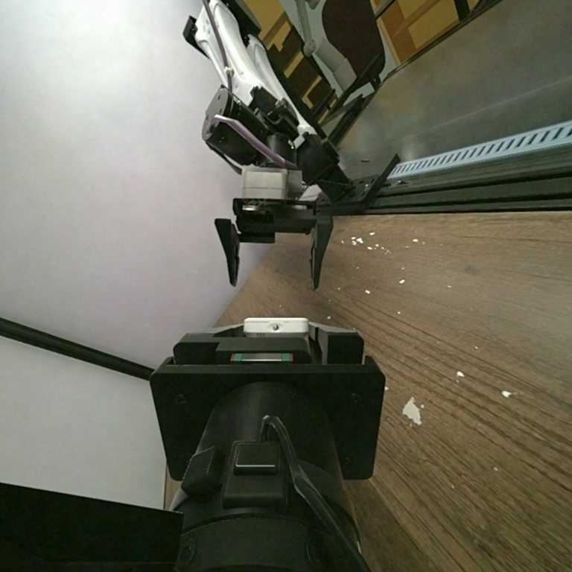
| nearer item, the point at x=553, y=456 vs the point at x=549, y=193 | the point at x=553, y=456 |
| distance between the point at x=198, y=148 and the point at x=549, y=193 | 75.8 cm |
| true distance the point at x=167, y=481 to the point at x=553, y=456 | 61.2 cm |
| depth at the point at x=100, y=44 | 52.1 cm |
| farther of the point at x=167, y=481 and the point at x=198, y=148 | the point at x=198, y=148 |
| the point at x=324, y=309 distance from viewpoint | 39.7 cm |
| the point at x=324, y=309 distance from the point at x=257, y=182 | 26.1 cm |
